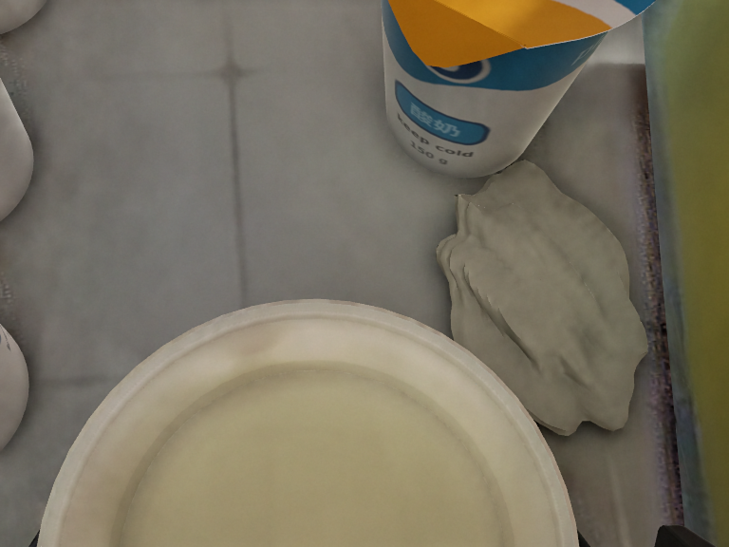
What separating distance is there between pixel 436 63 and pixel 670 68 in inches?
3.67

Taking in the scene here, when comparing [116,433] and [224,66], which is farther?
[224,66]

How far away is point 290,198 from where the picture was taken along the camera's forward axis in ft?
0.842

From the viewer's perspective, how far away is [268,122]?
10.45 inches

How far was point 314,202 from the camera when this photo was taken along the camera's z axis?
25.7 cm

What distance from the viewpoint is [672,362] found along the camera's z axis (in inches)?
8.87

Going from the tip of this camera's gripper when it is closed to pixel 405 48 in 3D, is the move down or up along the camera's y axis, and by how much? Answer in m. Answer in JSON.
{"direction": "up", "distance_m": 0.094}

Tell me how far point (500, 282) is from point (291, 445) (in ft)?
0.380

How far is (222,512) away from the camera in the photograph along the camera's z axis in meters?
0.128

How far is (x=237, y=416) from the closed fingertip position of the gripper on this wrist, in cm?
3.3

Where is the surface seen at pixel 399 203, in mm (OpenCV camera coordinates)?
(11, -22, 258)

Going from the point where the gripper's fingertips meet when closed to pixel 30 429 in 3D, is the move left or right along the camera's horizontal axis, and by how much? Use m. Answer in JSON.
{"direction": "left", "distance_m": 0.087}

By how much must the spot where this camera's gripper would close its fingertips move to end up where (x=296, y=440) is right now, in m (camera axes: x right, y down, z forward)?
(-0.005, -0.011, 0.025)

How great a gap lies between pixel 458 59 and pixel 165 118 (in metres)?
0.120

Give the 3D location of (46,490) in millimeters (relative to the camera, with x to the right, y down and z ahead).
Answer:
(-86, 59, 224)

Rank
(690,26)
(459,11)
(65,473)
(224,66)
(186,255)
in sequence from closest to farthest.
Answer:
(65,473) < (459,11) < (690,26) < (186,255) < (224,66)

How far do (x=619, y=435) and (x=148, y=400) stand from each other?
6.30 inches

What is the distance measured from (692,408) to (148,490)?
0.144 metres

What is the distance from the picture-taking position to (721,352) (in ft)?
0.651

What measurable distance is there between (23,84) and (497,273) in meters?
0.163

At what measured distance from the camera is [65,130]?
0.858 ft

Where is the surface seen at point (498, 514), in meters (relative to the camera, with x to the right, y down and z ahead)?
(0.021, 0.038, 0.129)

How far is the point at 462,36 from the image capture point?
176 millimetres

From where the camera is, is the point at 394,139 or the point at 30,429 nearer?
the point at 30,429

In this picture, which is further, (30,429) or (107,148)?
(107,148)

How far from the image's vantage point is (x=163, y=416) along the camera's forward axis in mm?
126

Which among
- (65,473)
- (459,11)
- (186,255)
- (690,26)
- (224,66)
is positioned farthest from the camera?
(224,66)
